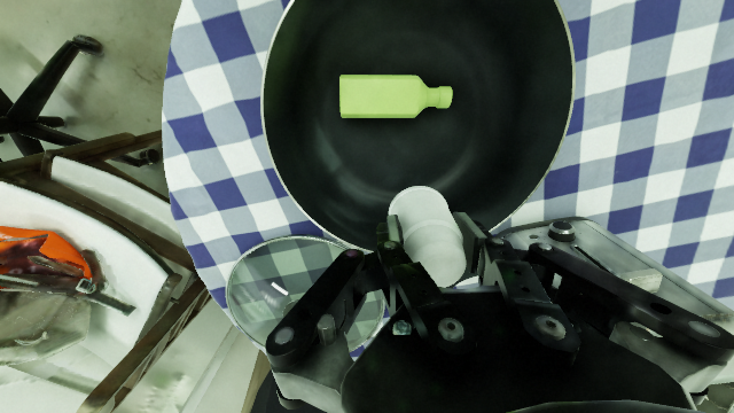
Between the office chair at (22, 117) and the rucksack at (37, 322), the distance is 75.5 cm.
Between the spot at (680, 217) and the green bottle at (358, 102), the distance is 46.6 cm.
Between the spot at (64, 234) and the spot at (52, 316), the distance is 17.8 cm.
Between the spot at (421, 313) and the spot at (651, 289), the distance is 27.2 cm.
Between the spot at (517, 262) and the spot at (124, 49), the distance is 137.8 cm.
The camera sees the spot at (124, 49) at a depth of 91.3 cm.
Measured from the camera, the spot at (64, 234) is 55.7 cm away.
